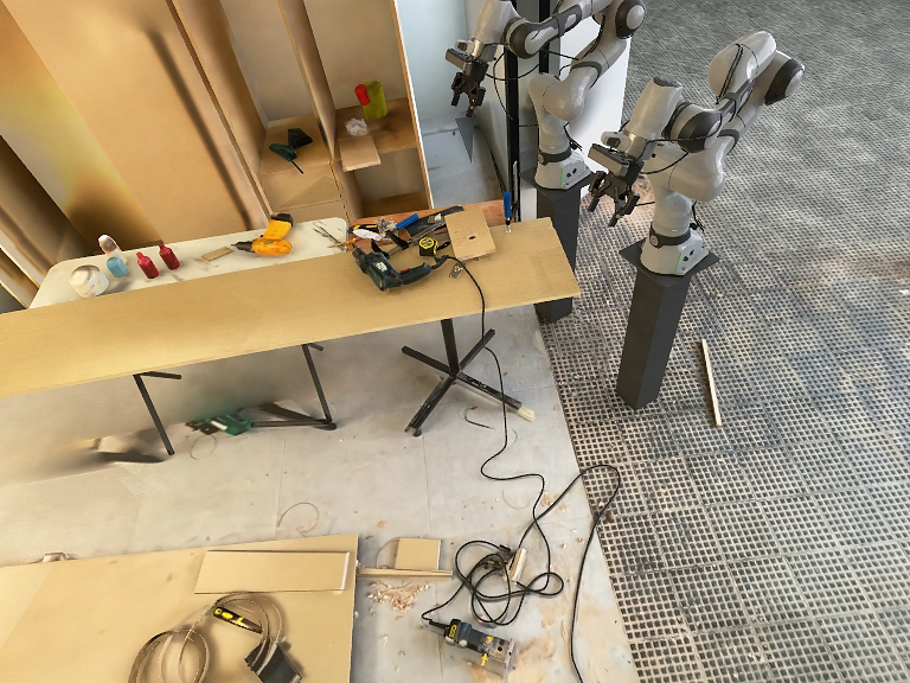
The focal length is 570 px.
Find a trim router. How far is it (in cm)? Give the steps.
Location: (455, 637)
Opposite edges: (443, 633), (510, 656)
Apparent size = √((510 - 443)² + (656 - 633)²) = 71 px
Physical size ≈ 23.6 cm
Distance = focal length × physical size / apparent size = 570 × 23.6 / 71 = 189.5 cm
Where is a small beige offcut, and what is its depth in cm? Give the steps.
Location: (422, 555)
Opposite edges: (398, 552), (439, 555)
Apparent size = √((439 - 398)² + (555 - 552)²) = 41 px
Physical size ≈ 16.0 cm
Distance = focal length × physical size / apparent size = 570 × 16.0 / 41 = 222.4 cm
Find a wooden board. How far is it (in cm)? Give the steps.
Location: (459, 223)
Opposite edges: (450, 239), (488, 228)
Apparent size = √((488 - 450)² + (239 - 228)²) = 40 px
Physical size ≈ 14.2 cm
Distance = focal length × physical size / apparent size = 570 × 14.2 / 40 = 202.3 cm
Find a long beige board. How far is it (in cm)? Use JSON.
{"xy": [76, 337], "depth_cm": 198.4}
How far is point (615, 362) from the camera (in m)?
2.68
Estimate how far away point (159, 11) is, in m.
2.18
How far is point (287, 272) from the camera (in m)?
2.09
